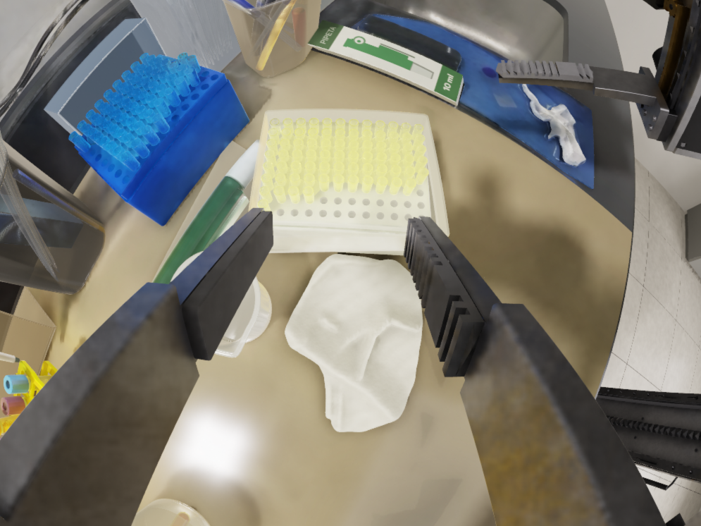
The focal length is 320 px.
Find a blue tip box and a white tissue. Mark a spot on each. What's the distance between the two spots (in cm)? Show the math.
Blue tip box: pixel (162, 108), depth: about 19.7 cm
White tissue: pixel (358, 368), depth: about 21.3 cm
Gap across the image: about 24.3 cm
Depth gap = 21.3 - 19.7 = 1.6 cm
Distance = sqrt(gap across the image^2 + depth gap^2) = sqrt(24.3^2 + 1.6^2) = 24.4 cm
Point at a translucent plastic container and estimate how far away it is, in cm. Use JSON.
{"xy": [284, 27], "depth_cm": 23.1}
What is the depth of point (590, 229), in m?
0.25
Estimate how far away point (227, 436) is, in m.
0.22
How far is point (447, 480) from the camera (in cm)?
20.7
